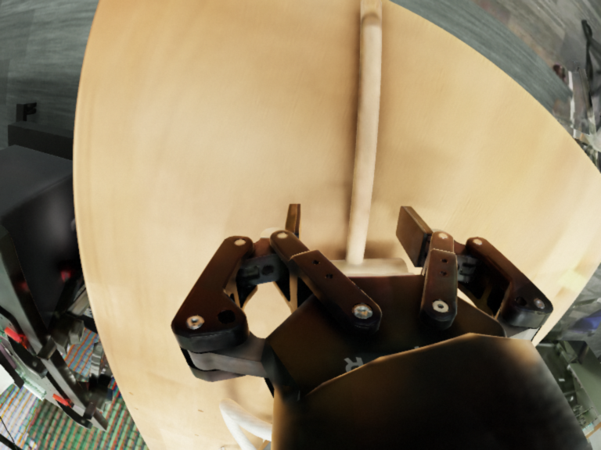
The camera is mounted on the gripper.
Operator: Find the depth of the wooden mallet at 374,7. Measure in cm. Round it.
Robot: 11 cm
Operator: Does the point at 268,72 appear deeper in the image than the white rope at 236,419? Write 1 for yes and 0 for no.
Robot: 0
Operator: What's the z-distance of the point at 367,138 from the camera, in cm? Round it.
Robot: 14 cm
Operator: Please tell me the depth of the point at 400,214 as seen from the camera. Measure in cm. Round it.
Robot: 16 cm
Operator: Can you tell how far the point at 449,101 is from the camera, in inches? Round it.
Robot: 6 in
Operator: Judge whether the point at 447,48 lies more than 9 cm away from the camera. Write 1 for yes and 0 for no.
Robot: 1
